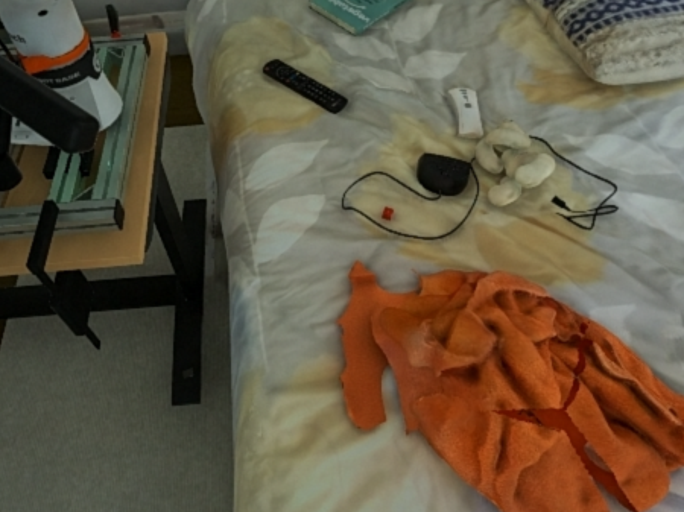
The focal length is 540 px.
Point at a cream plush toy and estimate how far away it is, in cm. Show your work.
Location: (509, 132)
Endpoints: (483, 138), (528, 188)
Apparent span = sqrt((528 - 483)**2 + (188 - 138)**2) = 67 px
Physical span ~ 12.5 cm
Distance = focal length * physical span / apparent span = 540 * 12.5 / 67 = 100.7 cm
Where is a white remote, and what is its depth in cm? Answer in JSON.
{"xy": [464, 111], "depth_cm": 109.1}
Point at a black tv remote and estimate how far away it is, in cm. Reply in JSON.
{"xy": [304, 82], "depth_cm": 115.8}
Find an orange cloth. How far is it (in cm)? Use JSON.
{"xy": [440, 339], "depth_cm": 66.5}
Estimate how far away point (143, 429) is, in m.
1.372
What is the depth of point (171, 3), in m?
2.225
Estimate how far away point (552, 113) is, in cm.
112.3
